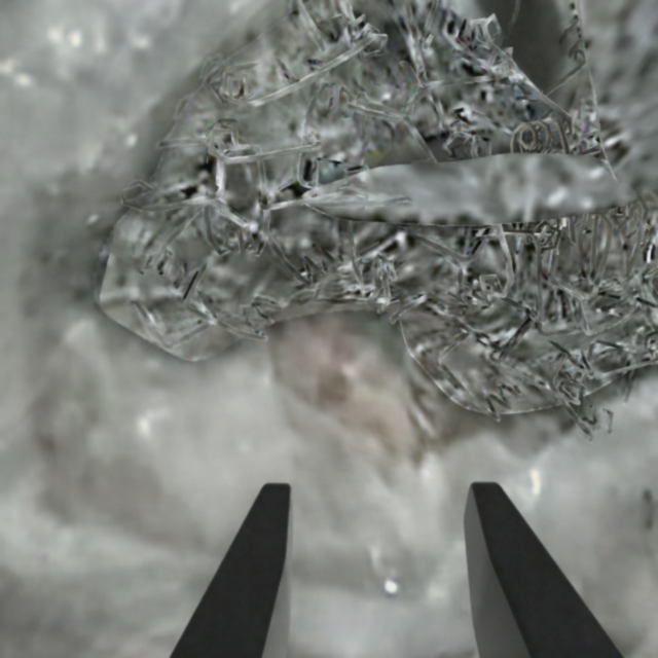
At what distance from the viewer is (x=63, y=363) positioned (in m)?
0.151

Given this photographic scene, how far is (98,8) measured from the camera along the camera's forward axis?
0.399ft

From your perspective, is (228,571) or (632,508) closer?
(228,571)

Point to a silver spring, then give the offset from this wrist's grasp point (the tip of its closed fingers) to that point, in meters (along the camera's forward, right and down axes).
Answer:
[527,126], offset (0.036, 0.032, -0.067)

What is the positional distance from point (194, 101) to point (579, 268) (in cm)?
8.9

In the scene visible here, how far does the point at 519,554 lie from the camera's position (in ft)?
0.329

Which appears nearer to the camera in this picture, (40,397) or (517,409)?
(40,397)

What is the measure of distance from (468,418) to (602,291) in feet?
0.133

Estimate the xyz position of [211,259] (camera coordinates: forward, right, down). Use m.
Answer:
(0.150, -0.023, -0.014)

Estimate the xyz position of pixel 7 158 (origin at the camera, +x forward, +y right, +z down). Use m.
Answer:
(0.125, -0.052, -0.028)

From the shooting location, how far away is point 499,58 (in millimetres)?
158

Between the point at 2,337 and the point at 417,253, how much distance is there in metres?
0.081

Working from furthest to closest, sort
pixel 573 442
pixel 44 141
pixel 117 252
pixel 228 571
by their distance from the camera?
pixel 573 442, pixel 117 252, pixel 44 141, pixel 228 571

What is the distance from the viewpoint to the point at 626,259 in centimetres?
17.2

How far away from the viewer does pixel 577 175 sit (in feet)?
0.470

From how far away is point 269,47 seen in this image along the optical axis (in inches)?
5.82

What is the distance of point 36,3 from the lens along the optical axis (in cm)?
11.8

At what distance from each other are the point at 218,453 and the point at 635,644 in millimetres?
100
